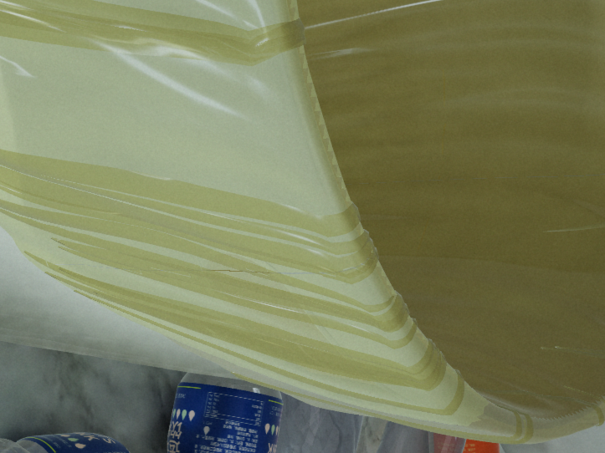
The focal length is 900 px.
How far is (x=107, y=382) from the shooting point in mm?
501

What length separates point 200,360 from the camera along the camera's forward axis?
0.878 ft

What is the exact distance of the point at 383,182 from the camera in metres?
0.437

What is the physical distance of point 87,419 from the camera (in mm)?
489

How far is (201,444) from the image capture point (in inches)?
19.49

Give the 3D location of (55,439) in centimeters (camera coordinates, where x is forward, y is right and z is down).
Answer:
(42.6, -11.7, 10.1)

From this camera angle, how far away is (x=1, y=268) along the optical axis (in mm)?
273

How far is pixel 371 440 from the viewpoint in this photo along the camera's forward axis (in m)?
0.701

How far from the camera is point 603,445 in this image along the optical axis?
802mm

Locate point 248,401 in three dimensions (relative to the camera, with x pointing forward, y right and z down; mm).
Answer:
(502, -30, 98)

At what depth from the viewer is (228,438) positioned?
495 mm
